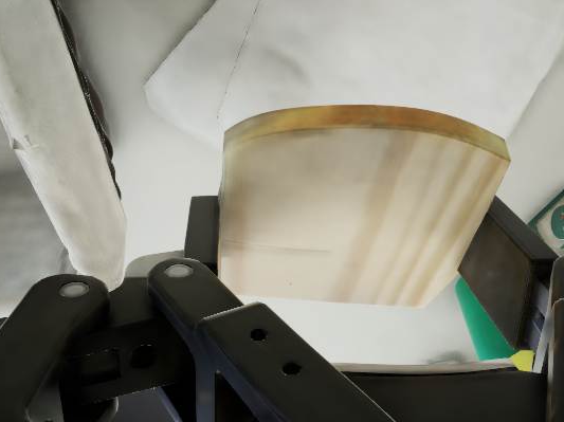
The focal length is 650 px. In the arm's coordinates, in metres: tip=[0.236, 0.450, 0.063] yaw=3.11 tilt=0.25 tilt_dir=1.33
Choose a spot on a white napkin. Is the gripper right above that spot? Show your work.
White napkin: at (188, 104)
Going straight down, the gripper lands at: (307, 44)
Gap right in the picture ~ -0.049 m
Gap up in the picture ~ -0.029 m
Picture right, in the arm's axes = (cos(yaw), sin(yaw)) = (cos(3.11), sin(3.11)) = (-1.000, 0.032)
Picture up, in the arm's axes = (-sin(yaw), cos(yaw)) = (-0.032, -1.000)
Move = gap right * picture right + gap up * picture up = -0.049 * (-1.000, 0.032) + (-0.029) * (-0.032, -1.000) = (0.050, 0.027) m
Target = tip + move = (0.236, 0.450) + (0.050, 0.027) = (0.286, 0.477) m
Length of the move = sqrt(0.050**2 + 0.027**2) = 0.057 m
Lined up (within 0.02 m)? 0.057 >= 0.02, so no
